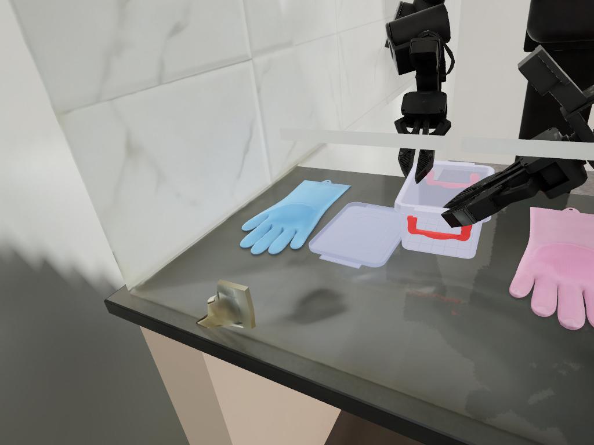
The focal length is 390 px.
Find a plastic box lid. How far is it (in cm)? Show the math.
Location: (355, 236)
Edges: (322, 229), (399, 242)
Size in pixels = √((399 - 322)² + (242 - 229)²) = 78 px
Real size ≈ 15.3 cm
Distance from the camera = focal length · real size / size in pixels = 390 · 15.3 / 78 = 76.5 cm
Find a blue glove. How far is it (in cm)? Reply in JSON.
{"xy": [300, 210], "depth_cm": 84.0}
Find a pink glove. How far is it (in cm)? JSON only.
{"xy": [567, 267], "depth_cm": 58.0}
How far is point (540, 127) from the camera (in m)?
1.041
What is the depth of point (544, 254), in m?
0.613
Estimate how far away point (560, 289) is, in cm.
55.1
